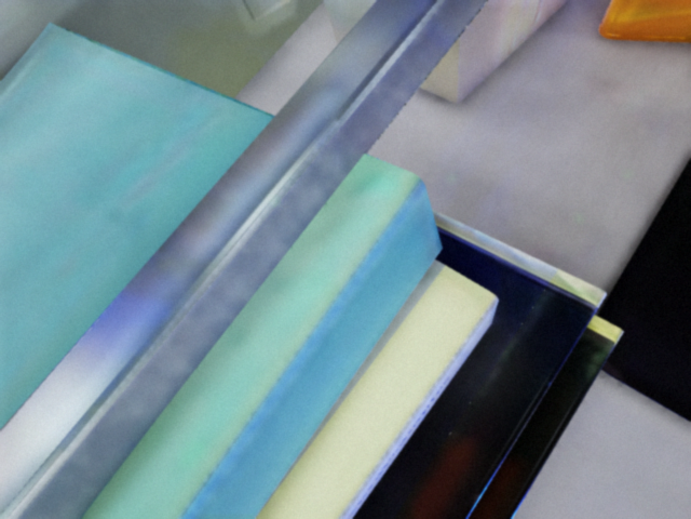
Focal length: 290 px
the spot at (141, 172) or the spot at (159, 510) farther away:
the spot at (141, 172)
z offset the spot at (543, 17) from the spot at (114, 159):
9.7 cm
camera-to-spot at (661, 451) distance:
9.2 cm
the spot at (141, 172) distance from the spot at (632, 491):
16.5 cm
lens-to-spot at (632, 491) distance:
9.0 cm
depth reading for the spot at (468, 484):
6.6 cm
